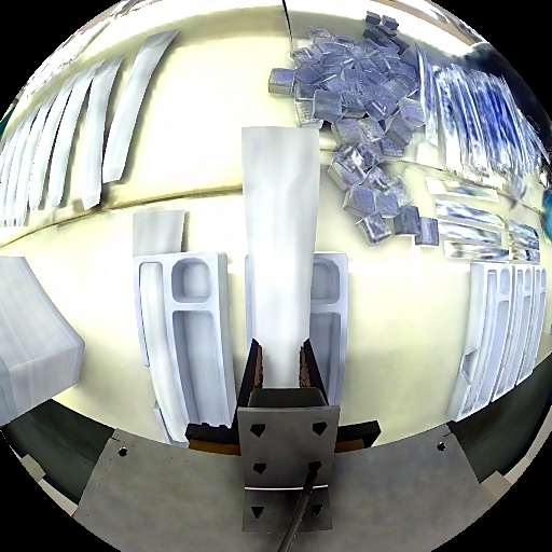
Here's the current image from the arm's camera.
What's the forward offset of the pale blue plastic tray at x=204, y=380 from the fingertips along the tool axis?
34 millimetres.
Does pointing the jaws straight at the small mottled block at x=350, y=161 require an upward or a downward shift in the gripper camera image?
[A] up
[B] down
A
Horizontal alignment with the small mottled block at x=350, y=161 requires moving which way, left or right?
[A] left
[B] right
B
What's the left-right and up-down distance between where the gripper is pointing and the pale blue plastic tray at x=204, y=380?
[A] right 82 millimetres / down 78 millimetres
[B] left 82 millimetres / up 78 millimetres
[C] left 82 millimetres / down 78 millimetres
[D] right 82 millimetres / up 78 millimetres
C
What's the distance from my viewpoint to the small mottled block at x=350, y=161?
[A] 192 millimetres
[B] 301 millimetres
[C] 471 millimetres
[D] 123 millimetres
A
Tell me which way, left or right, the TCP should go for the pale blue tray at x=513, y=298.
[A] left
[B] right
B
